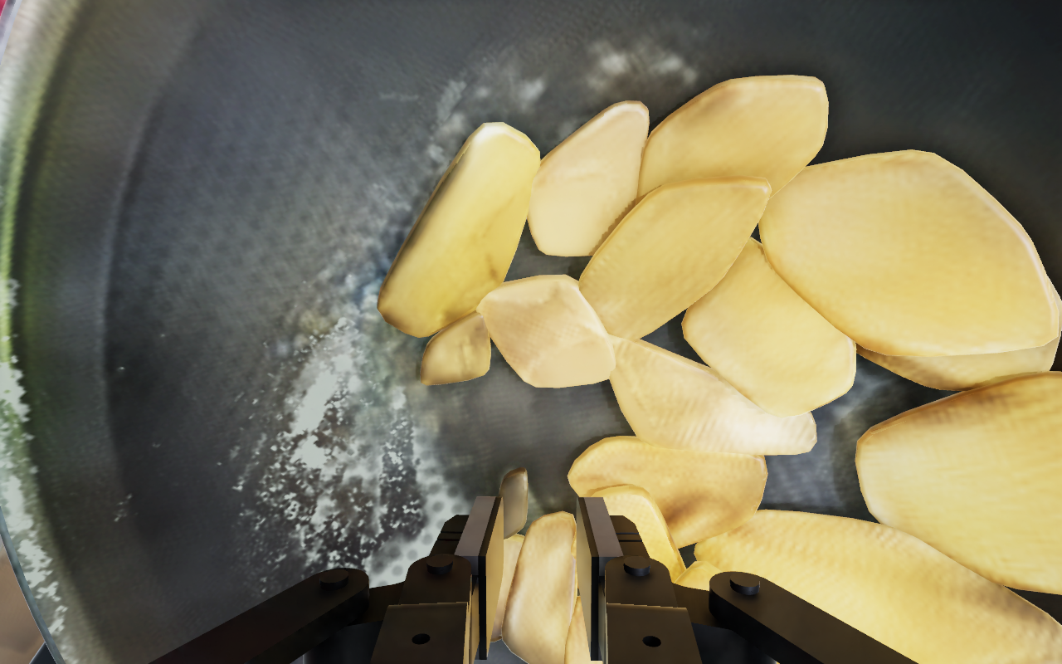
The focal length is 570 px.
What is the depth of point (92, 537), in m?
0.153
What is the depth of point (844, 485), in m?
0.177
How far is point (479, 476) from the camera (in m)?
0.203
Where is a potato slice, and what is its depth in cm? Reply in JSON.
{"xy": [668, 246], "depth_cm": 15.7}
